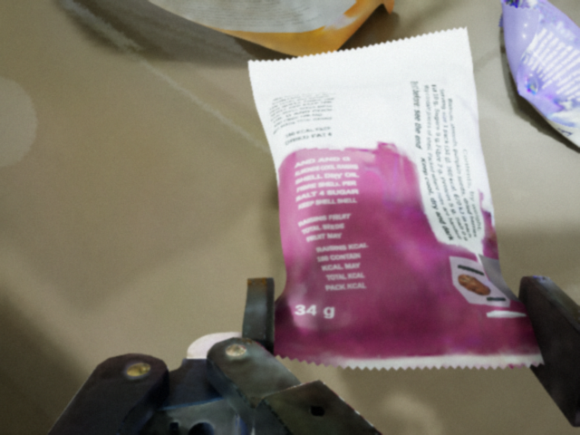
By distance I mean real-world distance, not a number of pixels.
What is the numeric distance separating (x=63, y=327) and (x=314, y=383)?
1.226 feet

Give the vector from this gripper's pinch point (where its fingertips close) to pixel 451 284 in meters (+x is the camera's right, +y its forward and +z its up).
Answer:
(0.013, -0.017, 0.006)

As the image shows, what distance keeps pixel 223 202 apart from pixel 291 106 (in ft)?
0.62

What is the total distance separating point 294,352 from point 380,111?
0.08 metres

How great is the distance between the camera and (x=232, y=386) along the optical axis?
104 millimetres

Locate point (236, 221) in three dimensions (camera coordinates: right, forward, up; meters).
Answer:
(-0.034, 0.370, -0.003)

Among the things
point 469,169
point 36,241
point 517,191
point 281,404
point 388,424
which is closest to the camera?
point 281,404

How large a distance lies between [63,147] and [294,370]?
0.723 feet

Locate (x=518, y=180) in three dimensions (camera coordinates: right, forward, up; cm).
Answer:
(11.9, 30.9, 1.9)

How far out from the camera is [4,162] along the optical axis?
435 mm

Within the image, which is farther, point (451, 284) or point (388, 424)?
point (388, 424)

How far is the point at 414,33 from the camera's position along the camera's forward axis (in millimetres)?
322

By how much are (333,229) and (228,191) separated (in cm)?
22.2

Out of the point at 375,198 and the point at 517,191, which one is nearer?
the point at 375,198

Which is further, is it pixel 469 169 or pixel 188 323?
pixel 188 323

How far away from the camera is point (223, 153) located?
1.213ft

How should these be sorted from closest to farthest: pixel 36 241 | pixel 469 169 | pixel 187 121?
pixel 469 169, pixel 187 121, pixel 36 241

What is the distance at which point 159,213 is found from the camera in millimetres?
390

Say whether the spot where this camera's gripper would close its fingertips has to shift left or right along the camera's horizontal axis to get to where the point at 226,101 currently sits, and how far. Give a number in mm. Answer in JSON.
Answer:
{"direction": "left", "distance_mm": 68}

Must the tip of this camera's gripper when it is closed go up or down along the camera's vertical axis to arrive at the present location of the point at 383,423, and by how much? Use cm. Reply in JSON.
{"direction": "down", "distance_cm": 9.7}

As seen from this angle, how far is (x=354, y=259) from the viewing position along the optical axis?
0.15 metres

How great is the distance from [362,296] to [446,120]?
2.78 inches

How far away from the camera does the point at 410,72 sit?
0.662ft

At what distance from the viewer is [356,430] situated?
0.283 ft

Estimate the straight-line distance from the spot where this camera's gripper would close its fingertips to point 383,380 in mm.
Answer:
191

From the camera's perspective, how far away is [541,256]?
308mm

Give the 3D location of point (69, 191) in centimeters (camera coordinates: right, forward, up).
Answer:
(-15.4, 41.6, 1.8)
